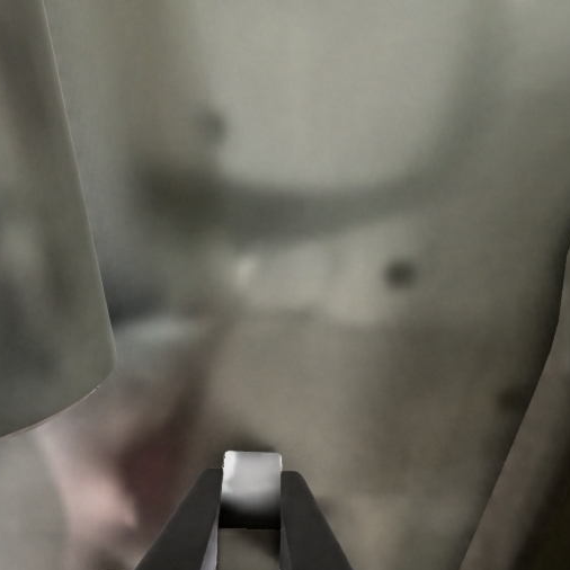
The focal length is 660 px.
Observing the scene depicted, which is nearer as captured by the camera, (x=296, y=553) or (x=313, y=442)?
(x=296, y=553)

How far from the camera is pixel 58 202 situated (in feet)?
0.249

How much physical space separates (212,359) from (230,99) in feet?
0.134

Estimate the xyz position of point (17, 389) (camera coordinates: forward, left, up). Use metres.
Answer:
(0.073, 0.030, -0.012)

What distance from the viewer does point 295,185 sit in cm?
9.8

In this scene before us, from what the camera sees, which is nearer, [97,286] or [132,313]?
[97,286]

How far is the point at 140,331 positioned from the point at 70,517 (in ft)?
0.132

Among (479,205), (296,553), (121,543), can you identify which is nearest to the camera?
(296,553)

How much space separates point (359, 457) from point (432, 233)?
0.040 metres

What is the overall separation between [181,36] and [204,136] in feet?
0.045

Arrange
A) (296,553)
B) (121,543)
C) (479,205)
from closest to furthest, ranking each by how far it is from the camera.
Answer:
1. (296,553)
2. (479,205)
3. (121,543)

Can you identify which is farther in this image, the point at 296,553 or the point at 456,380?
the point at 456,380

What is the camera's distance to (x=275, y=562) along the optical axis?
9.4cm

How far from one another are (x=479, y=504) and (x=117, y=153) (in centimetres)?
8.3

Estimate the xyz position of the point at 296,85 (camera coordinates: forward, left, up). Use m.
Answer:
(0.094, -0.002, 0.028)

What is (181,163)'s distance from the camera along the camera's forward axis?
9.8 centimetres

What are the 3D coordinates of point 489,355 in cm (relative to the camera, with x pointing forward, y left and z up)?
(10.5, -3.2, -1.1)

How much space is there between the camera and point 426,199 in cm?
9.8

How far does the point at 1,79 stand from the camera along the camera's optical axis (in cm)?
6.8

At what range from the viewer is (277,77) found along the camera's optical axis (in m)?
0.094

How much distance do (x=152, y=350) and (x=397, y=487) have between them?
4.8cm

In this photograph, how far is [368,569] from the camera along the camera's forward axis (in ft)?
0.391

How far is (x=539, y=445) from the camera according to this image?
95 millimetres
